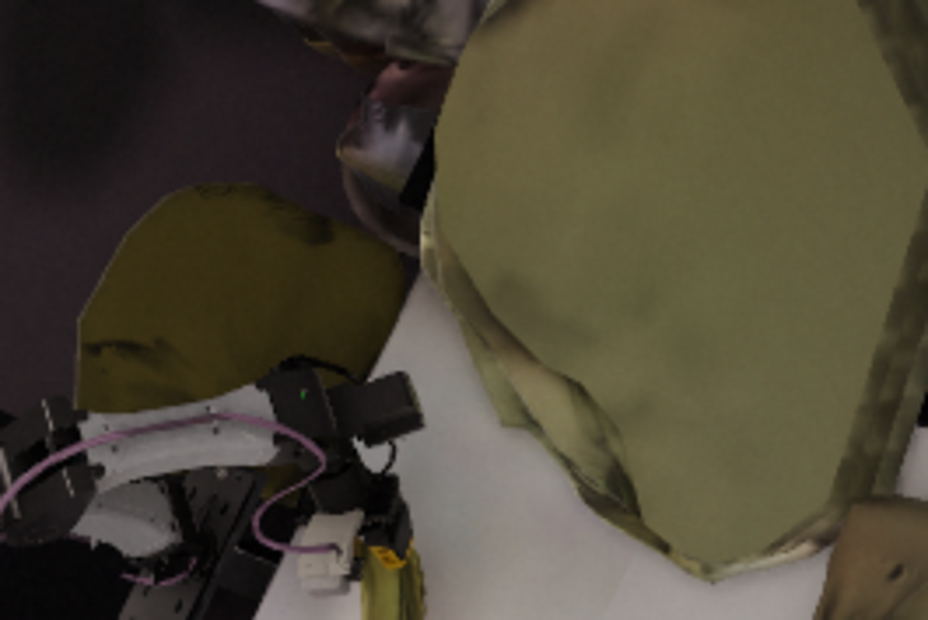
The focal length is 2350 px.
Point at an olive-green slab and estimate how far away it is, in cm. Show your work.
Location: (716, 317)
Edge pixels: (473, 280), (895, 280)
Size in pixels = 895 - 473 = 422 px
Actual size: about 40.8 cm
Depth = focal length * actual size / size in pixels = 2350 * 40.8 / 422 = 227.2 cm
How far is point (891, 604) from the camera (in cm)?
215.9
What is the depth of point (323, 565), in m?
2.185
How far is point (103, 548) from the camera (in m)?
2.848
